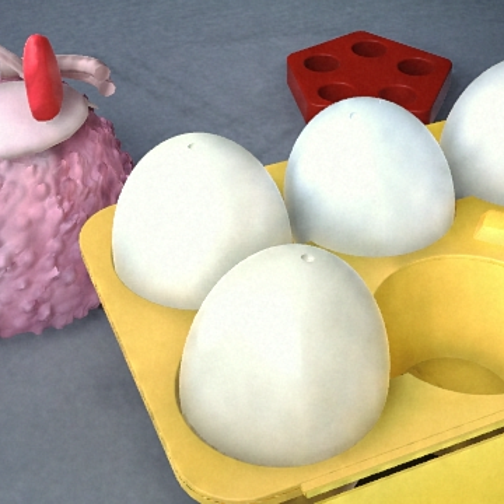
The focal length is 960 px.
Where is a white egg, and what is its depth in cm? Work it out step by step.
Location: (366, 161)
Edges: (284, 177), (452, 177)
Size in the image = 452 - 284 = 168 px
Physical size ≈ 3.8 cm
Depth = focal length × physical size / size in the image = 960 × 3.8 / 168 = 21.7 cm
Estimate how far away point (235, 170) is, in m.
0.200
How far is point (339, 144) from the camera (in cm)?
20.9
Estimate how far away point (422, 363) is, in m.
0.228
